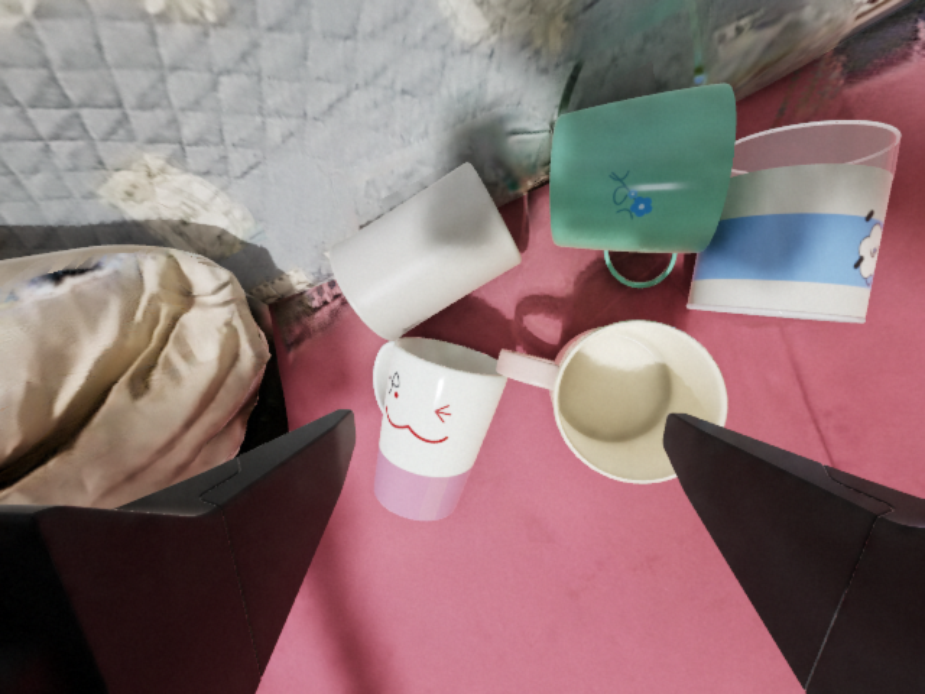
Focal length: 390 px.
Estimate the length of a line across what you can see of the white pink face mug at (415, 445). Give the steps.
Real span: about 12.7 cm
Opposite edges: (393, 513), (450, 342)
Span in pixels = sqrt((450 - 393)^2 + (513 - 342)^2) = 180 px
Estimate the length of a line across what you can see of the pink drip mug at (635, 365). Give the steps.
Real span: about 7.8 cm
Opposite edges: (563, 438), (674, 327)
Span in pixels = sqrt((674 - 563)^2 + (438 - 327)^2) = 157 px
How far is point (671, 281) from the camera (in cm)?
28.2
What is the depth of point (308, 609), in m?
0.355
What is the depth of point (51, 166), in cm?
27.1
